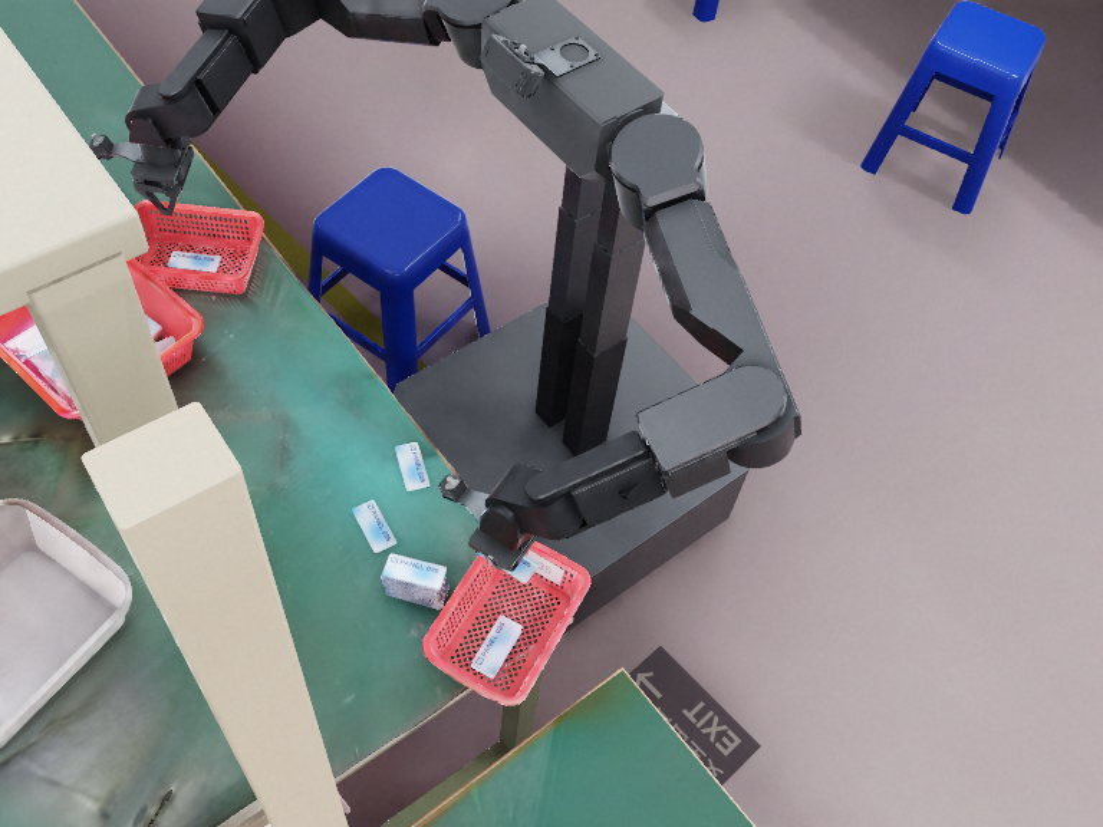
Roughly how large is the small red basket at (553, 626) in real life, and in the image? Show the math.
Physical span ≈ 22.6 cm
Opposite edges: (465, 684), (545, 546)
Span in the image = sqrt((545 - 465)^2 + (684 - 546)^2) = 160 px
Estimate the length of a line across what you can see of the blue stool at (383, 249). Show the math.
Physical span ≈ 38.8 cm
Opposite edges: (341, 195), (448, 330)
Span in the image = sqrt((448 - 341)^2 + (330 - 195)^2) = 172 px
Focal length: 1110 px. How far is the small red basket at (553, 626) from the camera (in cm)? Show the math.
Distance = focal length * physical span / span in the image = 1110 * 22.6 / 160 = 156.8 cm
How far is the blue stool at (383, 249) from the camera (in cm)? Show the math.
Distance = focal length * physical span / span in the image = 1110 * 38.8 / 172 = 250.4 cm
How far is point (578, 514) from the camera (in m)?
1.313
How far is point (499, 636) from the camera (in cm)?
154.0
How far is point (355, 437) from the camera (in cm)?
171.5
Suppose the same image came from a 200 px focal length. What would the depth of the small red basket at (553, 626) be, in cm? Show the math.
Distance = focal length * physical span / span in the image = 200 * 22.6 / 160 = 28.2 cm
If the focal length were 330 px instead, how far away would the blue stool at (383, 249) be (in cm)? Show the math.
Distance = focal length * physical span / span in the image = 330 * 38.8 / 172 = 74.4 cm
